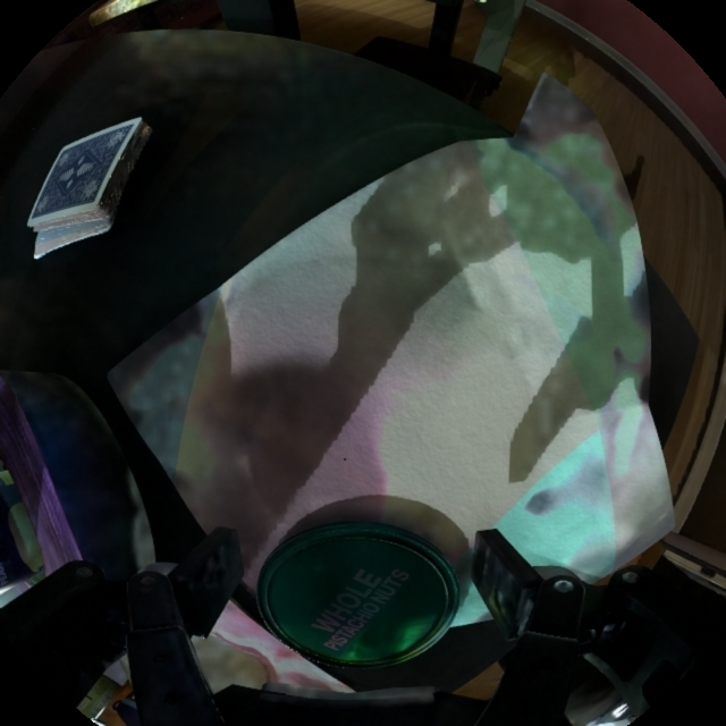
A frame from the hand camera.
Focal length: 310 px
If I drew a straight line from the green round lid at column 369, row 568 to the white napkin at column 479, row 376, how long would it be in cm?
Answer:
8.7 cm
From this vantage point, how far off is the white napkin at column 479, row 376 in cm?
Answer:
11.2 cm
From the camera's viewpoint, is the surface at column 70, row 416 closer in than the surface at column 672, row 403? True or false?
Answer:
True
